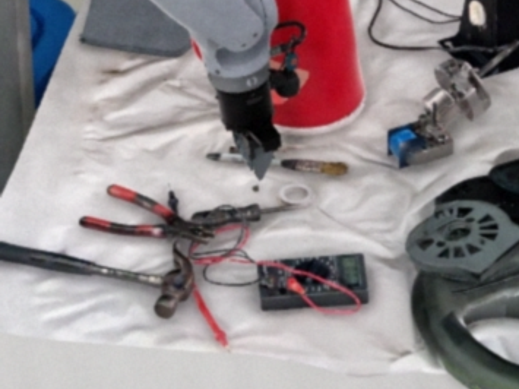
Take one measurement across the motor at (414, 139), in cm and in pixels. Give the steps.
Actual size ≈ 8.1 cm
Edge pixels: (387, 152), (445, 126)
Apparent size = √((445 − 387)² + (152 − 126)²) = 64 px
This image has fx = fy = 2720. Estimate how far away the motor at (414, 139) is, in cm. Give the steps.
Depth = focal length × actual size ÷ apparent size = 2720 × 8.1 ÷ 64 = 344.2 cm
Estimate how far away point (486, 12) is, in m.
3.62
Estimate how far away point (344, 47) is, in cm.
347.6
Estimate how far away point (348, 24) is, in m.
3.48
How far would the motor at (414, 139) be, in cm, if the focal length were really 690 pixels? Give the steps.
Depth = focal length × actual size ÷ apparent size = 690 × 8.1 ÷ 64 = 87.3 cm
